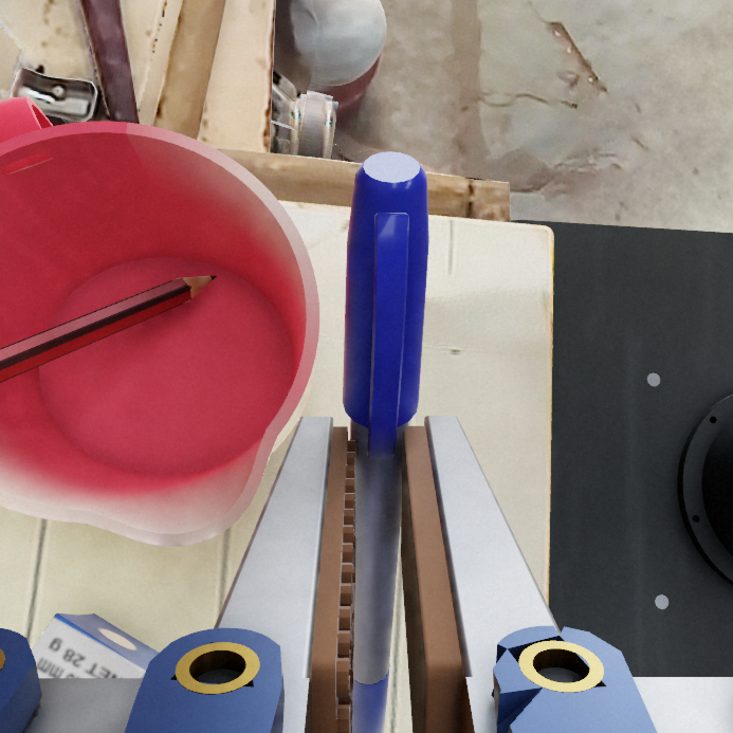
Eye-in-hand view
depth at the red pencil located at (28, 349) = 231mm
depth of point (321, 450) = 116mm
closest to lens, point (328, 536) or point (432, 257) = Point (328, 536)
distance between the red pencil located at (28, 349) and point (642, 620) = 695mm
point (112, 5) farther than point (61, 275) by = 124mm
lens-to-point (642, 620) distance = 807mm
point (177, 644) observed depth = 70mm
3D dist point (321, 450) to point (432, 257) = 198mm
